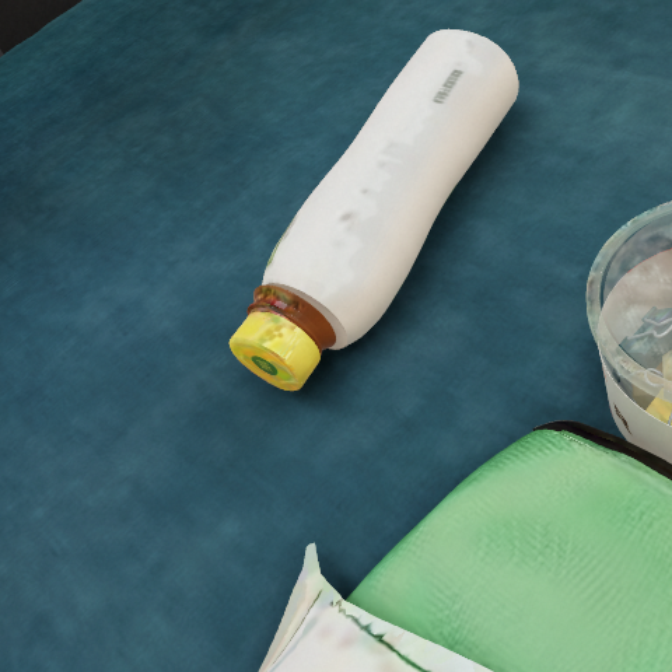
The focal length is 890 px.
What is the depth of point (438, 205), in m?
0.463
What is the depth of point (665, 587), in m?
0.322
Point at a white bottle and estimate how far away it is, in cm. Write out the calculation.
Position in the image: (438, 123)
Edges: (339, 159), (435, 218)
Apparent size = √((435 - 339)² + (218 - 159)²) = 113 px
Physical size ≈ 5.7 cm
Distance from the camera = focal length × physical size / apparent size = 890 × 5.7 / 113 = 44.9 cm
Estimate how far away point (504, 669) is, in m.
0.317
